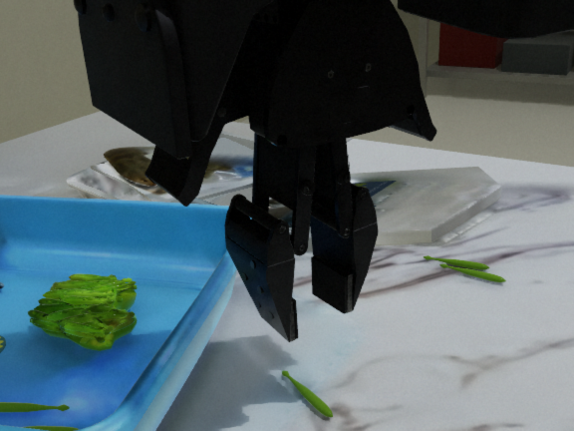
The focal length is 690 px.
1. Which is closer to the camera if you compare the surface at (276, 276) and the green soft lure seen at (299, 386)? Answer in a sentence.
The nearer to the camera, of the surface at (276, 276) and the green soft lure seen at (299, 386), is the surface at (276, 276).
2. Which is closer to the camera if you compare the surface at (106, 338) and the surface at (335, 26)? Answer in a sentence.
The nearer to the camera, of the surface at (106, 338) and the surface at (335, 26), is the surface at (335, 26).
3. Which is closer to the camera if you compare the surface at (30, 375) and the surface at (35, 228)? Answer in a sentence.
The nearer to the camera, of the surface at (30, 375) and the surface at (35, 228), is the surface at (30, 375).
